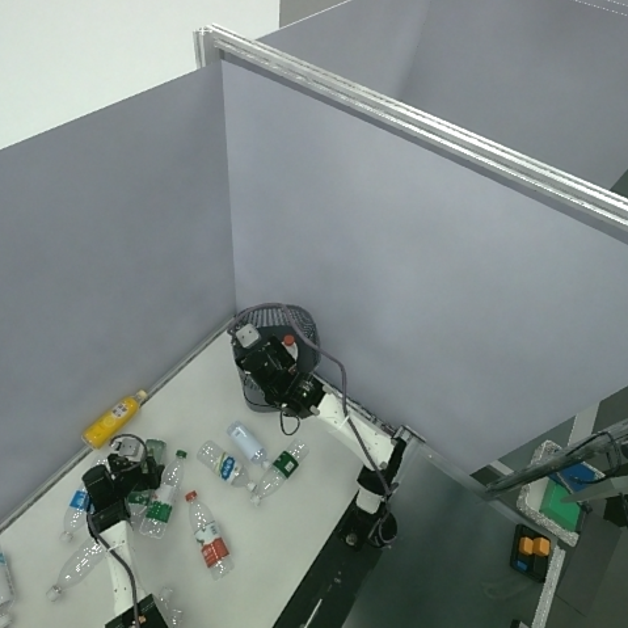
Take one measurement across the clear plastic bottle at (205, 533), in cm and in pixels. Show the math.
Real size: about 21.7 cm
Opposite edges: (190, 497), (225, 576)
Size in the image = sqrt((225 - 190)^2 + (576 - 497)^2) = 86 px
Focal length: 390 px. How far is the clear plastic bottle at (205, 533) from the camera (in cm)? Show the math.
Distance = focal length * real size / size in the image = 390 * 21.7 / 86 = 98.4 cm
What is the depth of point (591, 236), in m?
0.617
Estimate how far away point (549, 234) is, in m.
0.654
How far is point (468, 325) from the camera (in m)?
0.890
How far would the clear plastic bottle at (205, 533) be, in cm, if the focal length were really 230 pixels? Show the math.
Distance = focal length * real size / size in the image = 230 * 21.7 / 86 = 58.0 cm
